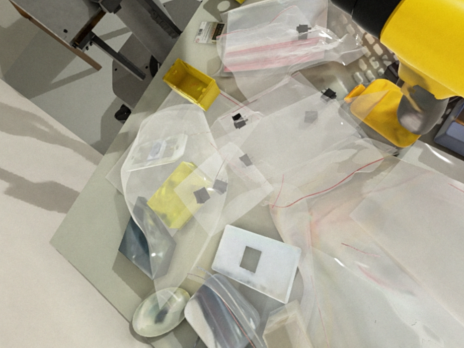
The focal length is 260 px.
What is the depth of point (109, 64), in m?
1.536
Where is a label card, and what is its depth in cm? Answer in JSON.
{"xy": [208, 31], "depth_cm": 47.9}
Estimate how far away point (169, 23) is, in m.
0.373
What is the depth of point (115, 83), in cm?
108.4
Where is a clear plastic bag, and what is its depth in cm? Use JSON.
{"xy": [240, 52], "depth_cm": 42.2}
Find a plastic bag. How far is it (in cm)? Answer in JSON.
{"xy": [209, 200], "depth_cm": 34.5}
